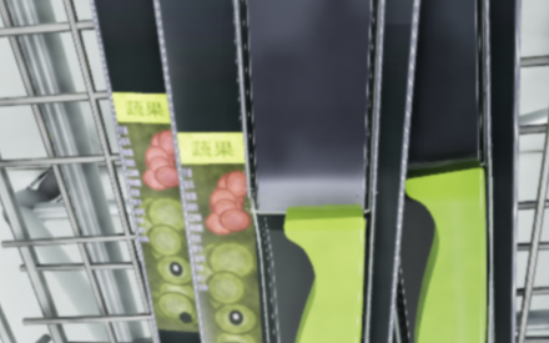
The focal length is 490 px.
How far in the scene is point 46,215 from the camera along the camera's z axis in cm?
57.5

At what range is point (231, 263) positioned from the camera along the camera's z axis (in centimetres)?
18.6

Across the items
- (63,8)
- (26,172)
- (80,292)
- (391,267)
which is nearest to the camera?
(391,267)

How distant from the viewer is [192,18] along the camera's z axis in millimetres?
153

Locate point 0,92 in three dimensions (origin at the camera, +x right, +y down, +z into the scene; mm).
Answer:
(-353, -101, 664)

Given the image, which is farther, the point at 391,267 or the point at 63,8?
the point at 63,8

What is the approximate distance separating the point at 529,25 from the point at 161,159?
54.5cm

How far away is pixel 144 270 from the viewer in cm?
21.8

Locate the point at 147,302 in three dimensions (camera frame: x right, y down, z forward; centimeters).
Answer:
(-6.0, 6.2, 23.3)

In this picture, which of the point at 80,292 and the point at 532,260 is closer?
the point at 532,260

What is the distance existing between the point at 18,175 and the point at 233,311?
2.031 ft

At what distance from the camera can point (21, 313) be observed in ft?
2.651

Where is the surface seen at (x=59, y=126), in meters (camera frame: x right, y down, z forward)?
(-0.098, -0.020, 0.233)

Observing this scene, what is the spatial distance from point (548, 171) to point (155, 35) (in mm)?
149

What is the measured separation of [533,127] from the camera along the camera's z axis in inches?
6.85

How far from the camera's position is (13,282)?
30.88 inches

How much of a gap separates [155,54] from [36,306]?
754 mm

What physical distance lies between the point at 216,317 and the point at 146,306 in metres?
0.052

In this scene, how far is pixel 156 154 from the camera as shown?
192 millimetres

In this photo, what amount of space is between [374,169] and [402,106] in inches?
0.87

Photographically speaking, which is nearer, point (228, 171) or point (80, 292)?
point (228, 171)

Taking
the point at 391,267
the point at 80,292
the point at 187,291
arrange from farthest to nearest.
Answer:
the point at 80,292, the point at 187,291, the point at 391,267

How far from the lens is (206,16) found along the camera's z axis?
0.500 ft
